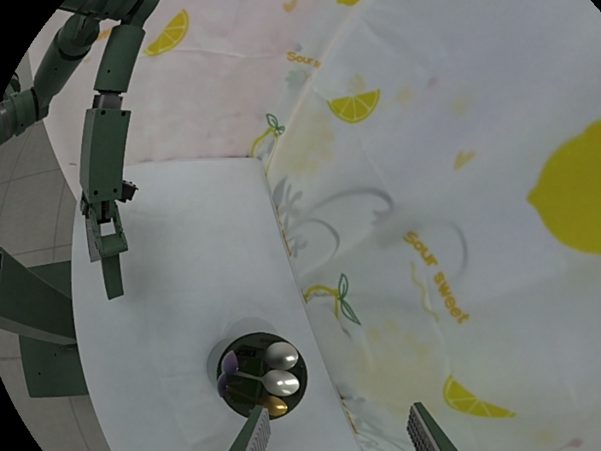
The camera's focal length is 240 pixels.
| end effector tip to the gold spoon at [273, 406] distance | 0.188 metres |
| the silver spoon at [280, 354] sideways correction | left 0.072 metres |
| gripper line to point [98, 163], vertical (wrist cam) | up 0.187 metres |
